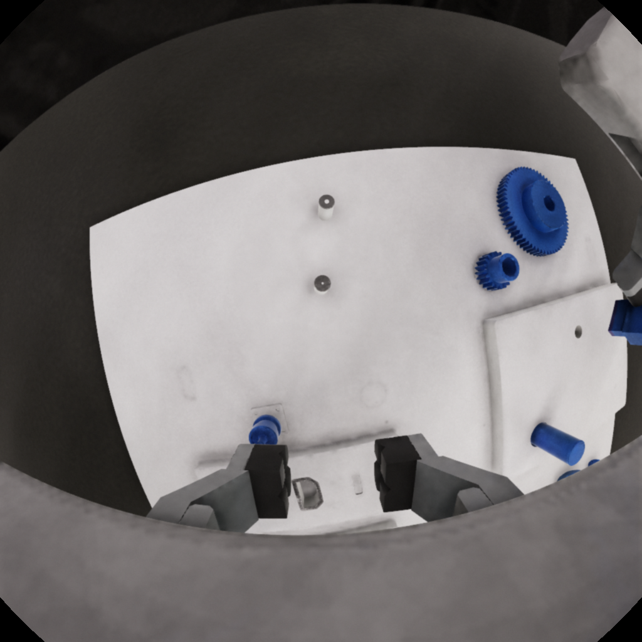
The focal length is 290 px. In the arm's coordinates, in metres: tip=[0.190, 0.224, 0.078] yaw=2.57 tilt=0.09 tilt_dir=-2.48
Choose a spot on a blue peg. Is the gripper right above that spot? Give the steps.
Blue peg: pixel (556, 447)
Where the gripper would land: (323, 403)
Offset right in the image: about 0.130 m
Offset up in the image: about -0.036 m
Image right, in the arm's axes = (cos(yaw), sin(yaw)) = (cos(2.57), sin(2.57)) = (-0.841, 0.541)
Image up, in the arm's axes = (-sin(yaw), cos(yaw)) = (-0.541, -0.841)
Move = offset right * image right + offset up * image up = 0.130 * (-0.841, 0.541) + (-0.036) * (-0.541, -0.841) = (-0.090, 0.101) m
Goal = tip + move = (0.190, 0.224) + (-0.090, 0.101) = (0.100, 0.325) m
Length of the move = sqrt((-0.090)^2 + 0.101^2) = 0.135 m
Lined up (within 0.02 m)? 0.135 >= 0.02, so no
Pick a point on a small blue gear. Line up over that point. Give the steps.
Small blue gear: pixel (505, 267)
Where the gripper would land: (323, 403)
Offset right in the image: about 0.109 m
Offset up in the image: about 0.069 m
Image right, in the arm's axes = (cos(yaw), sin(yaw)) = (cos(2.57), sin(2.57)) = (-0.841, 0.541)
Image up, in the arm's axes = (-sin(yaw), cos(yaw)) = (-0.541, -0.841)
Move = offset right * image right + offset up * image up = 0.109 * (-0.841, 0.541) + 0.069 * (-0.541, -0.841) = (-0.129, 0.001) m
Goal = tip + move = (0.190, 0.224) + (-0.129, 0.001) = (0.061, 0.225) m
Length of the move = sqrt((-0.129)^2 + 0.001^2) = 0.129 m
Lined up already (within 0.02 m)? 0.129 >= 0.02, so no
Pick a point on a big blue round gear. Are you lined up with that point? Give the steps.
Big blue round gear: pixel (525, 187)
Where the gripper would land: (323, 403)
Offset right in the image: about 0.140 m
Offset up in the image: about 0.123 m
Image right, in the arm's axes = (cos(yaw), sin(yaw)) = (cos(2.57), sin(2.57)) = (-0.841, 0.541)
Image up, in the arm's axes = (-sin(yaw), cos(yaw)) = (-0.541, -0.841)
Move = offset right * image right + offset up * image up = 0.140 * (-0.841, 0.541) + 0.123 * (-0.541, -0.841) = (-0.184, -0.028) m
Goal = tip + move = (0.190, 0.224) + (-0.184, -0.028) = (0.006, 0.196) m
Length of the move = sqrt((-0.184)^2 + (-0.028)^2) = 0.186 m
Lined up (within 0.02 m)? 0.186 >= 0.02, so no
